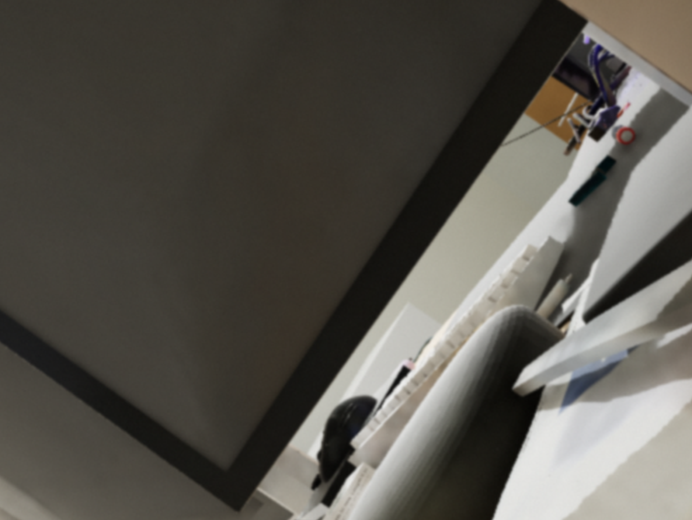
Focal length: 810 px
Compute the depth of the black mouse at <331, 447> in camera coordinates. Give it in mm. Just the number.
998
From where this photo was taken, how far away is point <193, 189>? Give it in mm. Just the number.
271
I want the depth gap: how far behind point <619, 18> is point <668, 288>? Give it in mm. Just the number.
97
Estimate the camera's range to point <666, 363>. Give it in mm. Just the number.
257
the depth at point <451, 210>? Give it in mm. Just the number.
270
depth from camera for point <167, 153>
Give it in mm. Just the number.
268
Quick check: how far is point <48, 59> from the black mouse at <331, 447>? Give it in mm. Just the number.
789
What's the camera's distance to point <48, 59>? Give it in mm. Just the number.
271
